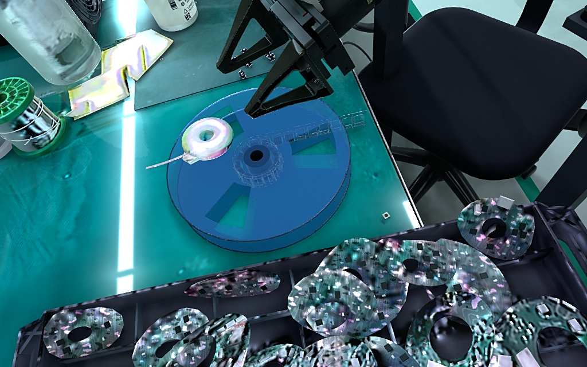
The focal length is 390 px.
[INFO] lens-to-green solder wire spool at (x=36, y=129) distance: 43cm
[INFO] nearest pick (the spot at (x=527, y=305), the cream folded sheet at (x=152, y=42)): The spot at (x=527, y=305)
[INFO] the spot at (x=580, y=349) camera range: 27cm
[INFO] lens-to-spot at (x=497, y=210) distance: 29cm
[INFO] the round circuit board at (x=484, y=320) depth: 26cm
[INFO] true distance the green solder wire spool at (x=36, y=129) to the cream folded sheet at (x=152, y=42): 18cm
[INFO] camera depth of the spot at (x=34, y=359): 32cm
